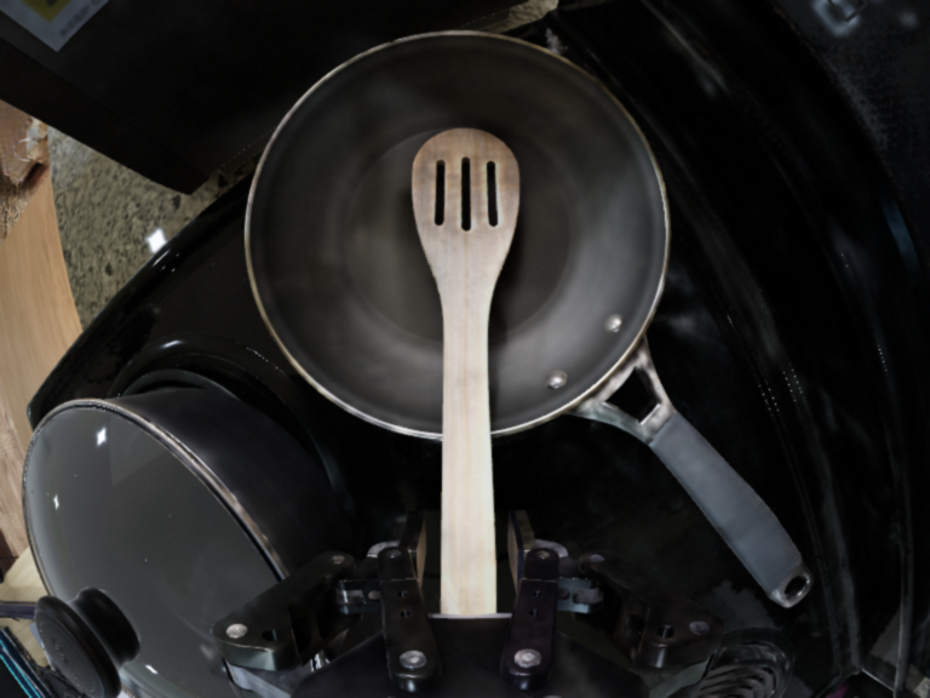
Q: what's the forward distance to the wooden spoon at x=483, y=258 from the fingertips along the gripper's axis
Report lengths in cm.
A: 2.9
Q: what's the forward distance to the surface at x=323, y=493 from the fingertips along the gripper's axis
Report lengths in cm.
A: 2.3
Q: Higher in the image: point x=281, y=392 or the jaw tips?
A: point x=281, y=392
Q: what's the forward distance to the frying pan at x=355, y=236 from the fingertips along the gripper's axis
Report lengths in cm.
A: 5.1
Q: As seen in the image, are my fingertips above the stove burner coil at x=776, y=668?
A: yes
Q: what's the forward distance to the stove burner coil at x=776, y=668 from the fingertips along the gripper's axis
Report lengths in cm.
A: 3.8
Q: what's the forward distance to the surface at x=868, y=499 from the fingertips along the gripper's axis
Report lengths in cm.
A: 1.3
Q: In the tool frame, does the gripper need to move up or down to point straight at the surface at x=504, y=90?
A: up
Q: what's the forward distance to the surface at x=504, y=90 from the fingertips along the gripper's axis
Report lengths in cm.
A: 4.2
